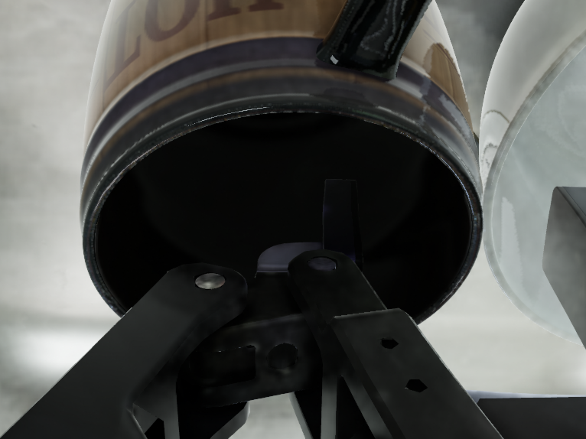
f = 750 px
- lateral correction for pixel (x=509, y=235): right
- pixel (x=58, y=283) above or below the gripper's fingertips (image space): below
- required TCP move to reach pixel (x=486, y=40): 26 millimeters to the right; 21 millimeters up; 98 millimeters forward
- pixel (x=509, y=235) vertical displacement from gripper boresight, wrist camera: 40 millimeters down
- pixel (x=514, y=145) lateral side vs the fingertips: right
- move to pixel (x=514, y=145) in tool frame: 40 millimeters to the right; 18 millimeters down; 103 millimeters forward
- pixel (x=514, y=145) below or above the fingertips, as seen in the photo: above
